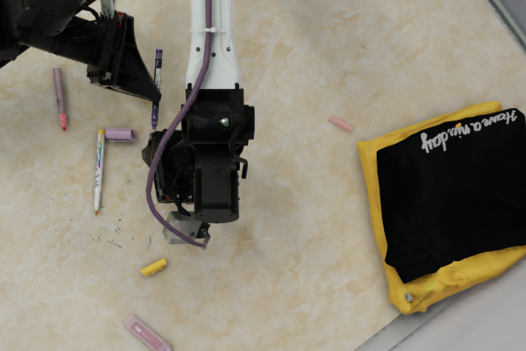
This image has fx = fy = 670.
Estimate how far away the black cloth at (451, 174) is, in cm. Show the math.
Actual size ≈ 21.0 cm
Opposite edges: (440, 123), (470, 256)
Apparent size = √((470 − 440)² + (256 − 123)²) = 136 px
Depth = focal length × actual size ÷ apparent size = 670 × 21.0 ÷ 136 = 103.5 cm
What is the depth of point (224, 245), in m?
1.081
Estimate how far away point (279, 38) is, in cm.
109.4
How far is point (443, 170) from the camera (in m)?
1.027
